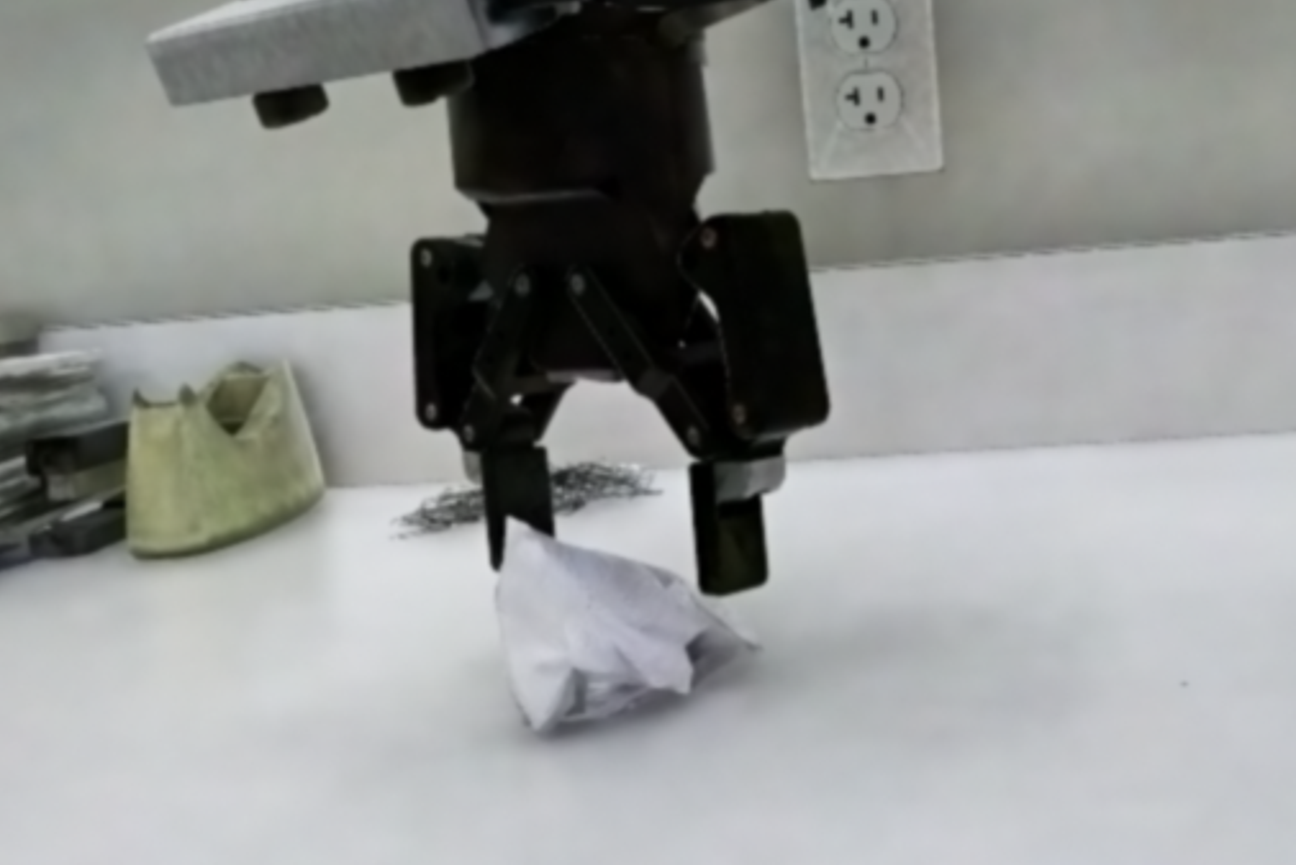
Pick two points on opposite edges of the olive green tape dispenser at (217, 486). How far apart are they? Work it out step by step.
True size ≈ 7.6 cm
Opposite edges: (191, 388), (233, 543)
Size in pixels = √((233 - 191)² + (543 - 388)²) = 161 px
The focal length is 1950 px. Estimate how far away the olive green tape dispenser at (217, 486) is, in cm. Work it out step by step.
Depth = focal length × true size / size in pixels = 1950 × 7.6 / 161 = 92.0 cm
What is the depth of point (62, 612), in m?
0.805
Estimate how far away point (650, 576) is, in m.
0.590
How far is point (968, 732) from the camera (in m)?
0.531
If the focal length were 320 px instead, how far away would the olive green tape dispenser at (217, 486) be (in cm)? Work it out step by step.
Depth = focal length × true size / size in pixels = 320 × 7.6 / 161 = 15.1 cm
